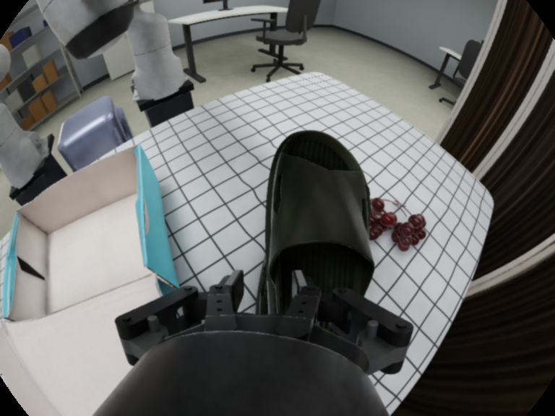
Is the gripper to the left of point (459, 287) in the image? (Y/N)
Y
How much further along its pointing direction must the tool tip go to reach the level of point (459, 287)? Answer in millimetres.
97 millimetres
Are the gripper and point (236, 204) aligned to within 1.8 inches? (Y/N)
N
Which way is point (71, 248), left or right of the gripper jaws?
left
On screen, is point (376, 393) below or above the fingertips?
below
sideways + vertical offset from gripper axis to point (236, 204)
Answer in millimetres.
left: 55 millimetres, up: 59 millimetres
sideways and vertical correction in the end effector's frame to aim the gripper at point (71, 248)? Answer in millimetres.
left: 356 millimetres, down: 15 millimetres
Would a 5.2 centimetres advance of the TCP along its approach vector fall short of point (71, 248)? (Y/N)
Y
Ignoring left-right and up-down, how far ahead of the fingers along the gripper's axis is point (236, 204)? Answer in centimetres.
17.6 centimetres
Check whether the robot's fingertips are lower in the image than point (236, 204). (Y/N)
Y
